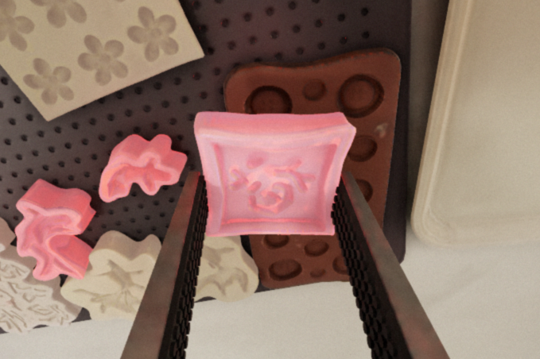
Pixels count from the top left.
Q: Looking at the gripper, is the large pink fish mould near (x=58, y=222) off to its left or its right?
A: Confirmed: left.
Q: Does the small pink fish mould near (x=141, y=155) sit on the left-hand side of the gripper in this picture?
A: Yep
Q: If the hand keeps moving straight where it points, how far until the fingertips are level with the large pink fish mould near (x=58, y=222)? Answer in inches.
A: Looks like 2.0 inches.
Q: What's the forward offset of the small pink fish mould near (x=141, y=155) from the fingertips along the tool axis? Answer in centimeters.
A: Roughly 5.0 centimeters ahead of the tips.
